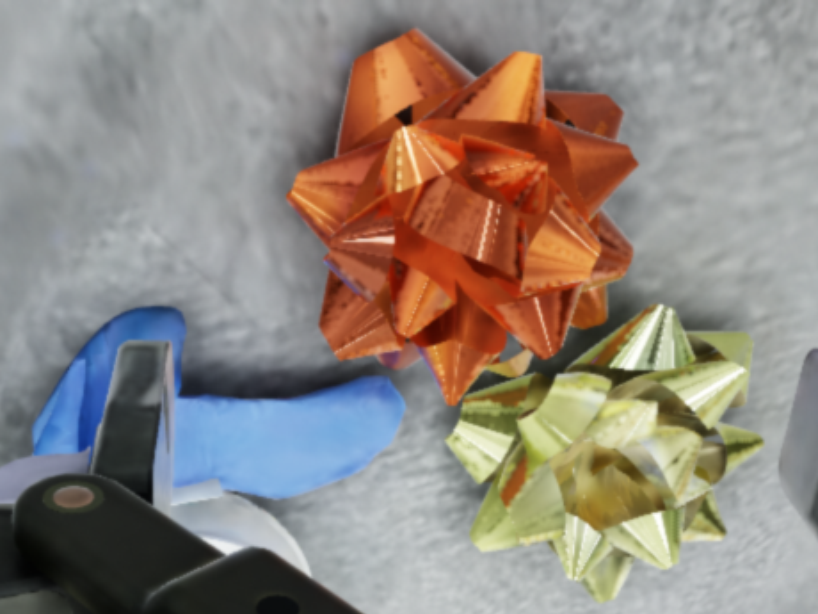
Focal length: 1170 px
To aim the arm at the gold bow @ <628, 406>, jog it 43 mm right and 33 mm down.
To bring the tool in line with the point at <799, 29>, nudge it right.
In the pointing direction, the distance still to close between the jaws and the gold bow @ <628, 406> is 51 mm.
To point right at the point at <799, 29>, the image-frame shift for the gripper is up.
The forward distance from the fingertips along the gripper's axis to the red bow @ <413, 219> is 41 mm.
